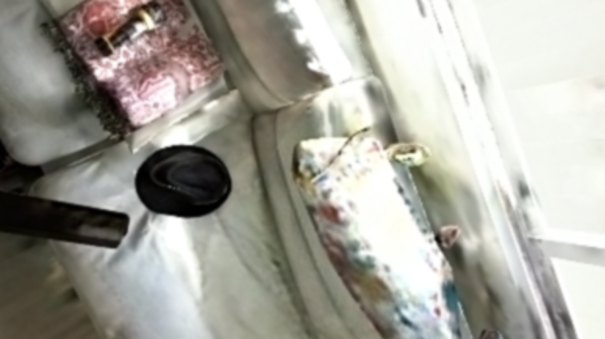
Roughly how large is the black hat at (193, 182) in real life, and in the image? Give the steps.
Actual span ~ 28.7 cm
Edges: (136, 173), (231, 188)
Span in pixels = sqrt((231 - 136)**2 + (188 - 173)**2) = 96 px
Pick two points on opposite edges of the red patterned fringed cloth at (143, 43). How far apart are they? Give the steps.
Actual span ~ 37.5 cm
Edges: (75, 87), (190, 14)
Span in pixels = sqrt((190 - 75)**2 + (87 - 14)**2) = 136 px
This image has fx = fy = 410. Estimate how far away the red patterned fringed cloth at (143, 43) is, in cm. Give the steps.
Distance = focal length * actual span / span in pixels = 410 * 37.5 / 136 = 113.1 cm
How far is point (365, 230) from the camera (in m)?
0.97
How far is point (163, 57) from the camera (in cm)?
110.7
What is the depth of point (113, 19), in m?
1.08
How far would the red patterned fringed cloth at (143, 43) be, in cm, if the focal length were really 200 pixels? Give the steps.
Distance = focal length * actual span / span in pixels = 200 * 37.5 / 136 = 55.1 cm
